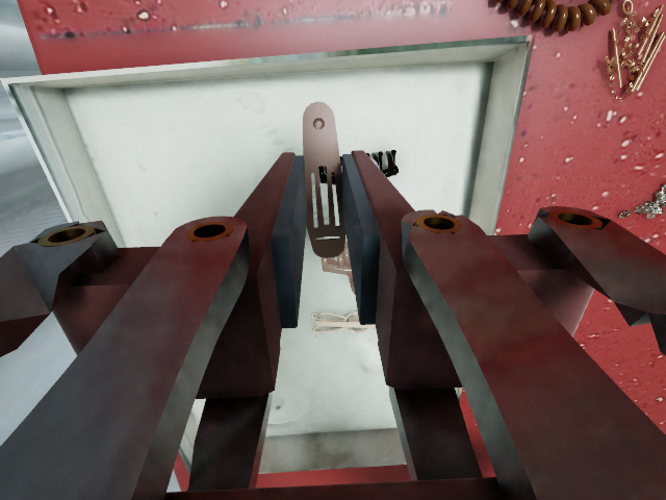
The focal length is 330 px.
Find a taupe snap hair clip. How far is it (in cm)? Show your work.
Location: (324, 149)
Edges: (318, 102), (327, 258)
Apparent size = sqrt((327 - 318)**2 + (258 - 102)**2) = 156 px
Actual size ~ 5.3 cm
Distance = focal length * actual size / apparent size = 330 * 5.3 / 156 = 11.2 cm
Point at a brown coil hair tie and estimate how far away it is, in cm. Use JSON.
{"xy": [552, 5], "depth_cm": 14.3}
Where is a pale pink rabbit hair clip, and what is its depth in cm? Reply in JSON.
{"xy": [348, 324], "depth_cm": 22.8}
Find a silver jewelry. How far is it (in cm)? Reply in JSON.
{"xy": [656, 204], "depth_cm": 19.8}
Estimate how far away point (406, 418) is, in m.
0.049
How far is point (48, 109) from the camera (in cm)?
15.0
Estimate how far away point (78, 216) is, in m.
0.164
